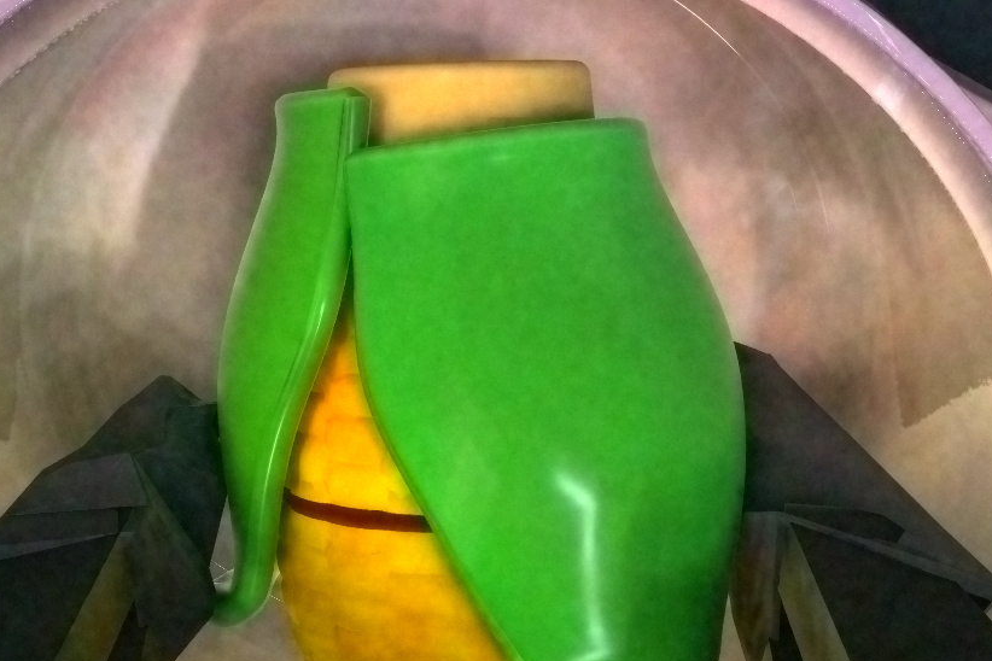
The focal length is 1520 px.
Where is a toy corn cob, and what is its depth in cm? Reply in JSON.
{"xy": [541, 374], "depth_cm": 12.1}
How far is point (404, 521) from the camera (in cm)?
13.0
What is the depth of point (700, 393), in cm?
12.6
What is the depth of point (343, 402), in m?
0.13
